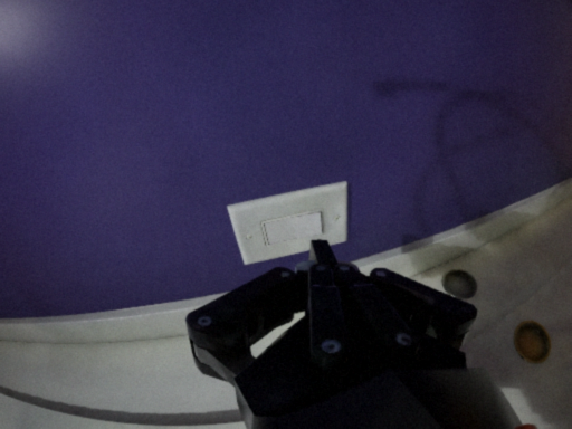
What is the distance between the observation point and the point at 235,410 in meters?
0.227

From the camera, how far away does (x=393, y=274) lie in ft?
0.398

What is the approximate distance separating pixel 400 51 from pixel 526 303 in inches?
13.51

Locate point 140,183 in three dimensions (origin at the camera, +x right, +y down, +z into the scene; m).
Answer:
(-0.140, -0.029, 0.217)

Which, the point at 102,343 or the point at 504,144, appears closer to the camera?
the point at 504,144

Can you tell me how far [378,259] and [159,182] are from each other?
27.8 centimetres

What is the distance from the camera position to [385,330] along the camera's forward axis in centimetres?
7.6

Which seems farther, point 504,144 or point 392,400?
point 504,144

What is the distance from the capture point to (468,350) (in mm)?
200

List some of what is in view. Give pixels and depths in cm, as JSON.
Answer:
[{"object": "white light switch", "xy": [313, 199], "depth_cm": 25.8}]

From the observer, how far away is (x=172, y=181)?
22.4 centimetres

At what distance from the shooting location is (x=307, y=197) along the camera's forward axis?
25.5 cm

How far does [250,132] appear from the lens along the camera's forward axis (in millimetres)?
217

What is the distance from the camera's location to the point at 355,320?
93mm

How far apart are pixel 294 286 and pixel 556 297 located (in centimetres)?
39.4

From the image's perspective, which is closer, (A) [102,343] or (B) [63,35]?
(B) [63,35]

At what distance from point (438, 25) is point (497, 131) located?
0.185 meters

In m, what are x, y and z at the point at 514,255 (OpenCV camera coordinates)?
(0.416, 0.074, 0.332)
